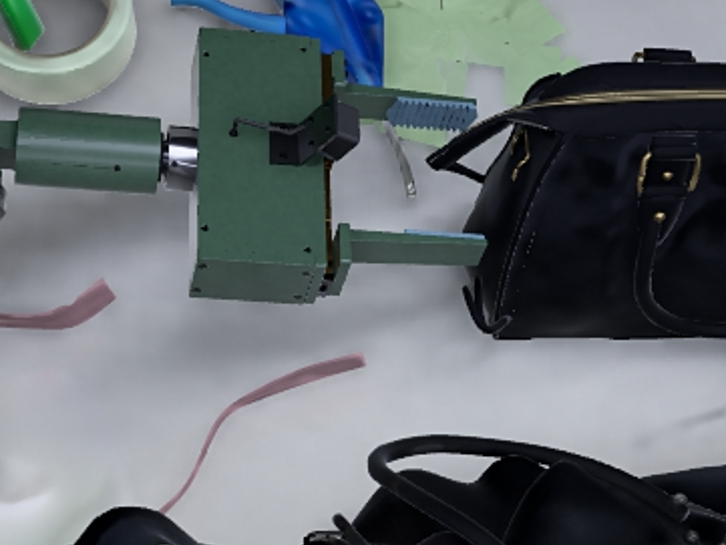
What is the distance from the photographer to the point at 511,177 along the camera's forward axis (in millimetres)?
1076

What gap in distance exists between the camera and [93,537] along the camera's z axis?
78.3cm

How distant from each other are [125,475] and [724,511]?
348 millimetres

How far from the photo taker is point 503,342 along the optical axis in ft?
3.878

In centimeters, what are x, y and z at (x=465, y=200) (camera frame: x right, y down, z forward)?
(6.6, -4.6, 122.4)

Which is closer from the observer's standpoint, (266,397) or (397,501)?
(397,501)

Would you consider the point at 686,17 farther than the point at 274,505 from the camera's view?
Yes

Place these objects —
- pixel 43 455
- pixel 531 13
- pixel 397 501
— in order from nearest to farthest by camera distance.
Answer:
pixel 397 501 < pixel 43 455 < pixel 531 13

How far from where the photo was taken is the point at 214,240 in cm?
101.7

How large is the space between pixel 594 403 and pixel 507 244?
13.8cm

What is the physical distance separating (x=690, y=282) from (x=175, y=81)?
358 mm

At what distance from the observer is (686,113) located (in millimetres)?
1034

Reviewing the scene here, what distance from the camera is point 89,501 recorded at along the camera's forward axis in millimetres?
1107

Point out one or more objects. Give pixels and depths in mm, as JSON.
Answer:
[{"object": "green paper scrap", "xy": [463, 27], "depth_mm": 1280}, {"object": "pale green tape roll", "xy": [67, 71], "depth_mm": 1168}]

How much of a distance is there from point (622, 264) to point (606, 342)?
91mm

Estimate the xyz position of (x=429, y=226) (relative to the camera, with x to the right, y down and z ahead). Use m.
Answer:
(0.042, -0.029, 1.213)

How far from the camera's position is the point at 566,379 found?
1.176m

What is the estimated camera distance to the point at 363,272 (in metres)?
1.193
